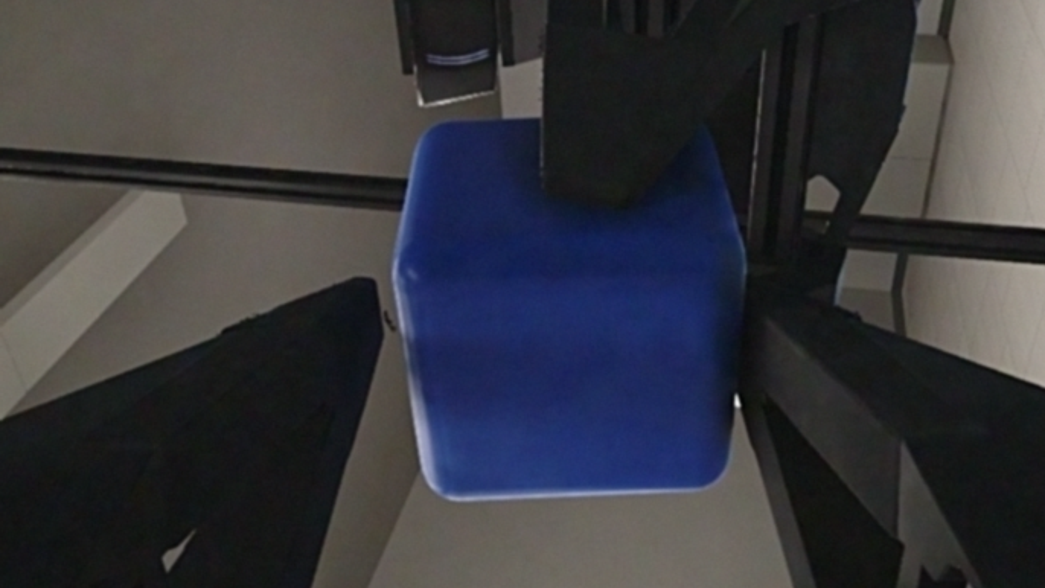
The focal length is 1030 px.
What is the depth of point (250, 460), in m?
0.11
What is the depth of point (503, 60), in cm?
29.5
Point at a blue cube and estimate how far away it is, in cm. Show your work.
Position in the image: (488, 267)
Edge pixels: (397, 313), (743, 298)
Size in pixels = sqrt((743 - 397)^2 + (313 - 298)^2) = 346 px
Actual size ≈ 4.4 cm
Depth = focal length * actual size / size in pixels = 1030 * 4.4 / 346 = 13.1 cm
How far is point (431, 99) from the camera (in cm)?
31.0
